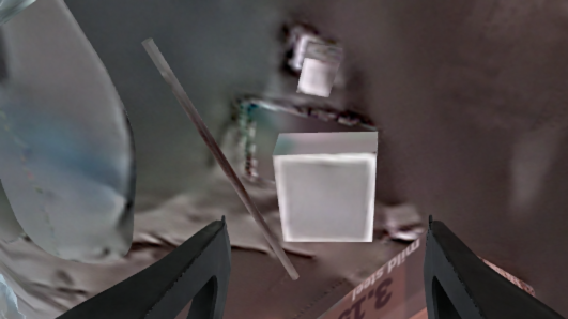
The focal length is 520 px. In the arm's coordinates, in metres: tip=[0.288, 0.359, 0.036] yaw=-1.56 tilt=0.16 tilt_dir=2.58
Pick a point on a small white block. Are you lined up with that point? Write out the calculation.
Small white block: at (334, 164)
Spot straight below the gripper: (334, 181)
Error right in the image ≈ 0.000 m
Error up in the image ≈ 0.008 m
Image right, in the arm's axes = (cos(yaw), sin(yaw)) = (cos(-1.56), sin(-1.56)) = (0.011, -1.000)
Image up, in the arm's axes = (-sin(yaw), cos(yaw)) = (1.000, 0.011)
Move = error right · image right + error up · image up = 0.000 · (0.011, -1.000) + 0.008 · (1.000, 0.011) = (0.008, 0.000) m
New position = tip + move = (0.288, 0.359) + (0.008, 0.000) = (0.296, 0.359) m
Distance to move = √(0.008² + 0.000²) = 0.008 m
Lined up (within 0.02 m)? 0.008 < 0.02, so yes
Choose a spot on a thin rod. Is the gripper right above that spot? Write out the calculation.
Thin rod: at (282, 256)
Spot straight below the gripper: (334, 181)
Error right in the image ≈ -0.024 m
Error up in the image ≈ -0.055 m
Image right, in the arm's axes = (cos(yaw), sin(yaw)) = (cos(-1.56), sin(-1.56)) = (0.011, -1.000)
Image up, in the arm's axes = (-sin(yaw), cos(yaw)) = (1.000, 0.011)
Move = error right · image right + error up · image up = -0.024 · (0.011, -1.000) + (-0.055) · (1.000, 0.011) = (-0.055, 0.023) m
New position = tip + move = (0.288, 0.359) + (-0.055, 0.023) = (0.233, 0.382) m
Distance to move = √((-0.055)² + 0.023²) = 0.060 m
Lined up (within 0.02 m)? 0.060 ≥ 0.02, so no
